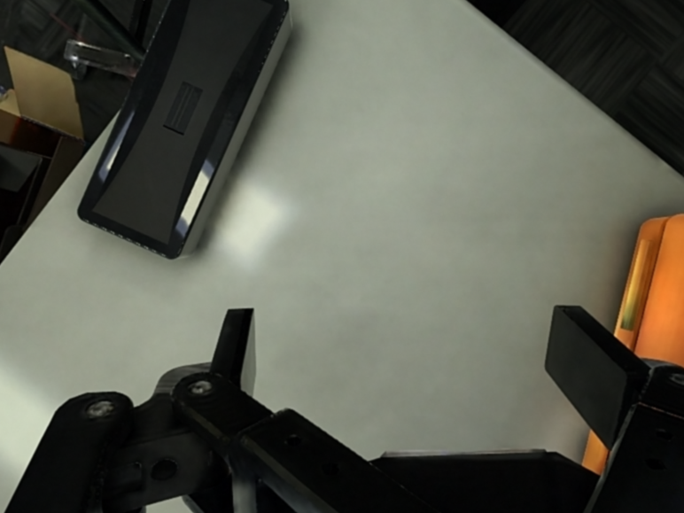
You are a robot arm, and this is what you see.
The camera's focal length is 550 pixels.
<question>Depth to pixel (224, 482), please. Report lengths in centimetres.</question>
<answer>11.5 cm</answer>
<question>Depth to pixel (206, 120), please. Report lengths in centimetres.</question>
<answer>23.2 cm</answer>
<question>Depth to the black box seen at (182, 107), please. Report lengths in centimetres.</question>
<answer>23.1 cm</answer>
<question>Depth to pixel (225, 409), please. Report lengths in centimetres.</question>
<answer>10.2 cm</answer>
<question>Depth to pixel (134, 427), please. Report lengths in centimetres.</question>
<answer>10.5 cm</answer>
